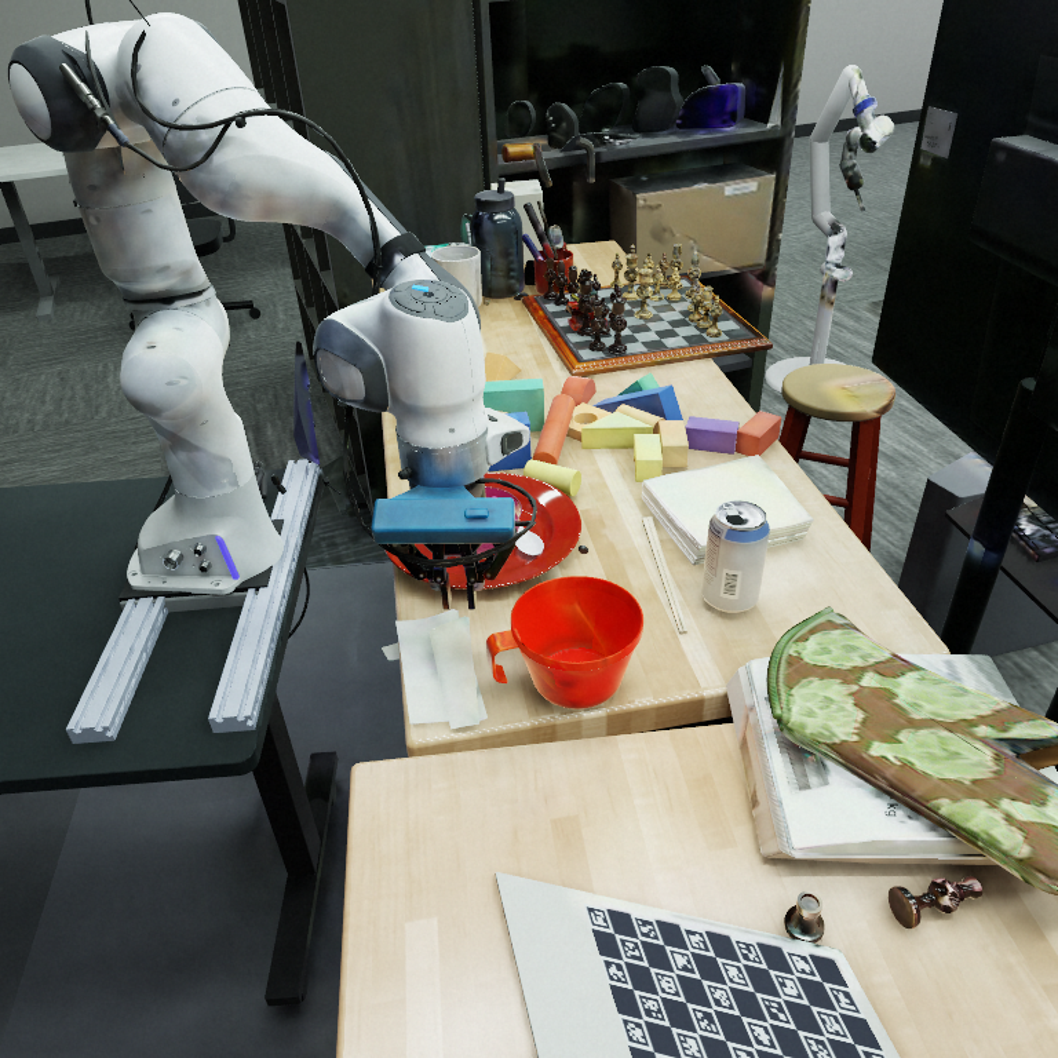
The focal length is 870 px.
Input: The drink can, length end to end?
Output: 126 millimetres.
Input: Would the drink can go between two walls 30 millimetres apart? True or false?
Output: False.
